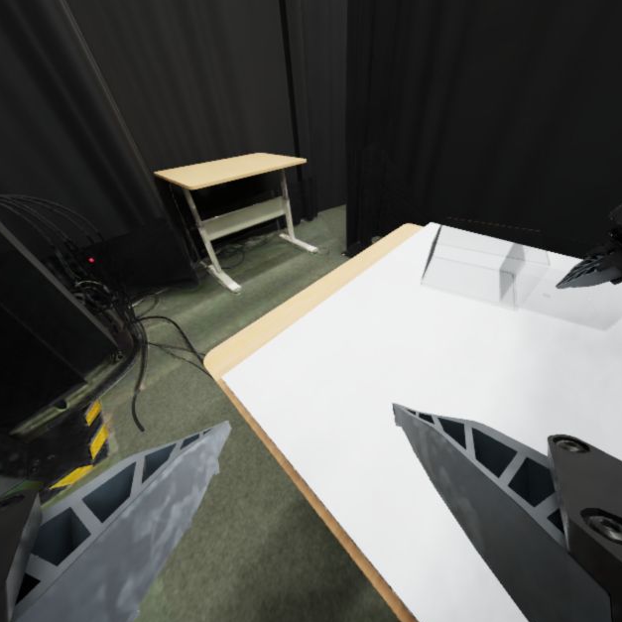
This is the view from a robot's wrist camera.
With the spot at [459, 505] set to zero depth, the clear plastic box at [480, 251] sits at 331 millimeters.
The direct distance between the spot at [355, 413] and the clear plastic box at [480, 251] works out to 367 millimeters.
Judging by eye, the spot at [256, 460] is 923 millimeters from the camera.
